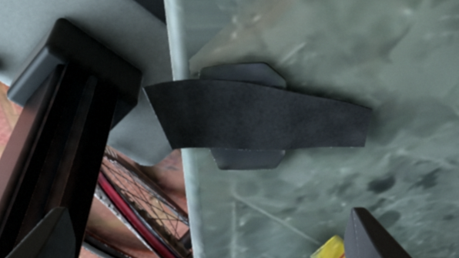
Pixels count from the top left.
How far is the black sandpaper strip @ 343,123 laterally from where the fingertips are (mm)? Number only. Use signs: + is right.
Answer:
63
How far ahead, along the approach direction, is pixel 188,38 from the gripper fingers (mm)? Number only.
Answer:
111
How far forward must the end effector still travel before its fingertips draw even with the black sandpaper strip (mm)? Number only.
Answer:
110
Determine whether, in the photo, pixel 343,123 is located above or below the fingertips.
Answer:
above
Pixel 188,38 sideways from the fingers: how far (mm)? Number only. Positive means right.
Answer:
-10
